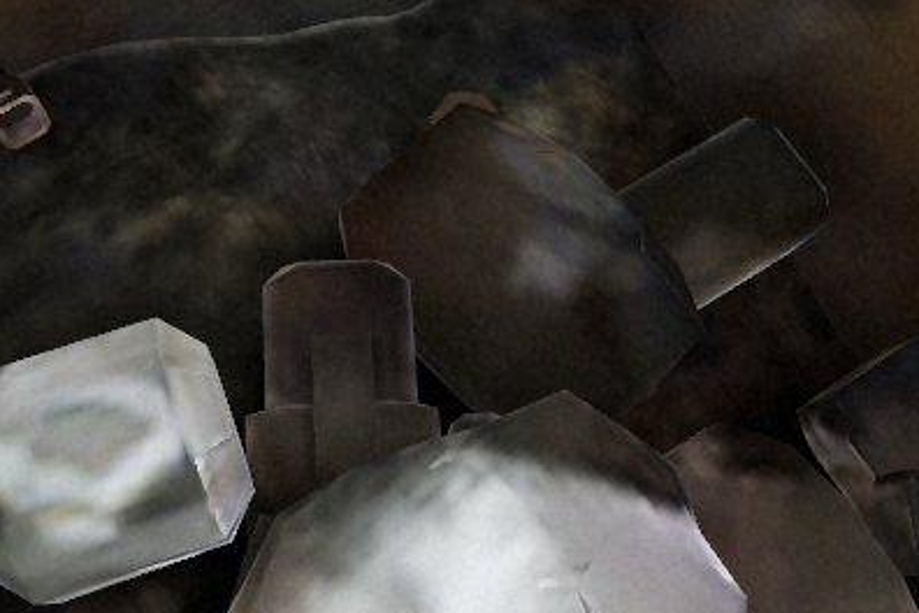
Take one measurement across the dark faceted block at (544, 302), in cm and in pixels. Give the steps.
Actual size ≈ 5.5 cm
Endpoints: (403, 151), (637, 401)
Size in pixels = sqrt((637 - 403)^2 + (401 - 151)^2) = 342 px
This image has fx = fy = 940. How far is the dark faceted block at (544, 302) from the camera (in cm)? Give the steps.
Depth = focal length * actual size / size in pixels = 940 * 5.5 / 342 = 15.1 cm
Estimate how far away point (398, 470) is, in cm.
11.9
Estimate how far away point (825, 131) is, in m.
0.21
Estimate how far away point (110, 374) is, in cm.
10.9
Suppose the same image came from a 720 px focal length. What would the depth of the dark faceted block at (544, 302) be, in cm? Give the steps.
Depth = focal length * actual size / size in pixels = 720 * 5.5 / 342 = 11.6 cm
